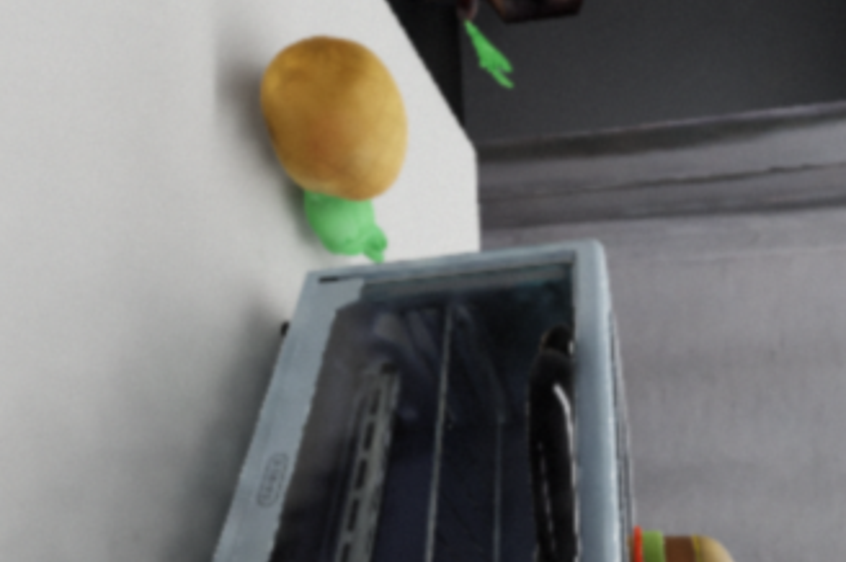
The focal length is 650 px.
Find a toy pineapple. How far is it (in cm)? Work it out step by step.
Location: (341, 137)
Edges: (285, 170), (409, 128)
Apparent span = sqrt((409 - 285)^2 + (170 - 128)^2) = 131 px
Actual span: about 8.0 cm
Depth = focal length * actual span / apparent span = 650 * 8.0 / 131 = 39.7 cm
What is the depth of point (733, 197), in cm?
116.6
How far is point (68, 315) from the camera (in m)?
0.25
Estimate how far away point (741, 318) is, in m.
1.15
